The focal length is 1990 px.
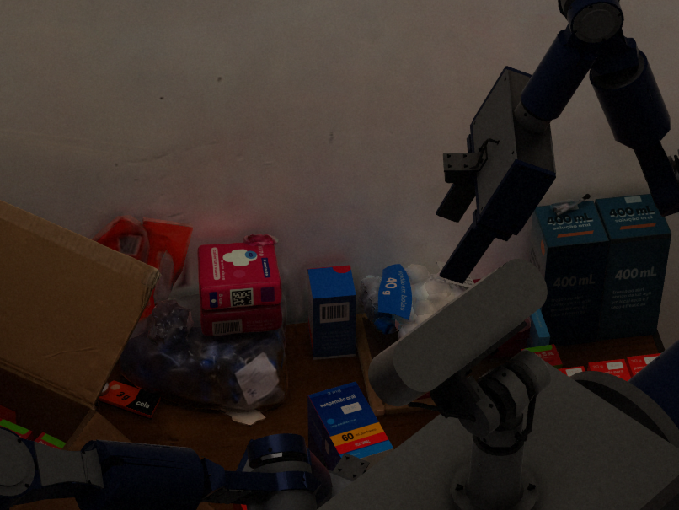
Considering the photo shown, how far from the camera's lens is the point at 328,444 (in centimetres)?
207.7

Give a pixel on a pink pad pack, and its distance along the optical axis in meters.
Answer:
[237,276], 2.239 meters

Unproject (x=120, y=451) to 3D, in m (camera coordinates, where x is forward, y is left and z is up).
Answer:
(1.579, 0.174, -0.156)

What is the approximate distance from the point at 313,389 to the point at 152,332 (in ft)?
0.66

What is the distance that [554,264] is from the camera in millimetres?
2286

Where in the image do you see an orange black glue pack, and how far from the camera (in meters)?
(141, 405), 2.296 meters

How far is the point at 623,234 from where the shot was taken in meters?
2.28

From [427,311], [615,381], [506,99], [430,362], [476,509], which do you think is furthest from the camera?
[427,311]

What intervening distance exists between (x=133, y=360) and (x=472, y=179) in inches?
19.14

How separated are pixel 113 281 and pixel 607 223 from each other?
0.64 meters

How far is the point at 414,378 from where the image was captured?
141.8cm

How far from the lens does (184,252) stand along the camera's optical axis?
2269 millimetres

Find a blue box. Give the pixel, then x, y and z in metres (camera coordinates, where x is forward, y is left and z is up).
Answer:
(335,289), at (2.306, 0.004, -0.040)

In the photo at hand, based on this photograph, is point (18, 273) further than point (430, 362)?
Yes

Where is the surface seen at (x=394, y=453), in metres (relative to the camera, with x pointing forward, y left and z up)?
(1.577, -0.044, -0.158)

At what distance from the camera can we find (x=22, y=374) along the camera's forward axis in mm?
1951

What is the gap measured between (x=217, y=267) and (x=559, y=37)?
0.55m

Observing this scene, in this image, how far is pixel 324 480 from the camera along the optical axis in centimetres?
179.0

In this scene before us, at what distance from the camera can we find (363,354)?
2355mm

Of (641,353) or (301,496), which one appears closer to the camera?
(301,496)
